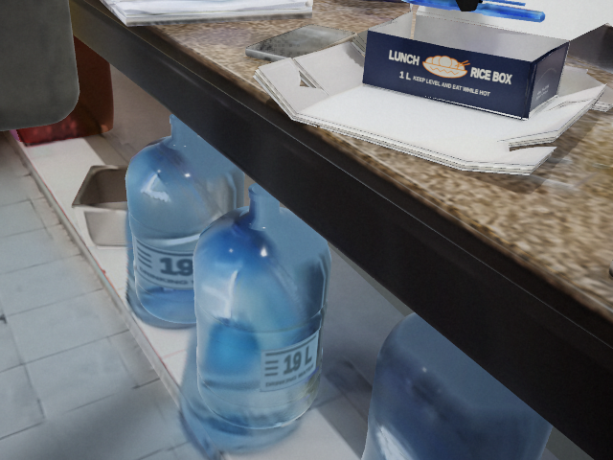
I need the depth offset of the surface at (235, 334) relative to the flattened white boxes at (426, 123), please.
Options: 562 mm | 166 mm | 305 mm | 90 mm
562 mm
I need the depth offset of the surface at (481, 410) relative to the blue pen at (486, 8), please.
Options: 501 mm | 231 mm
231 mm
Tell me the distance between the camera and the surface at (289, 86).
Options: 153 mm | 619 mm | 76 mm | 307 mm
619 mm
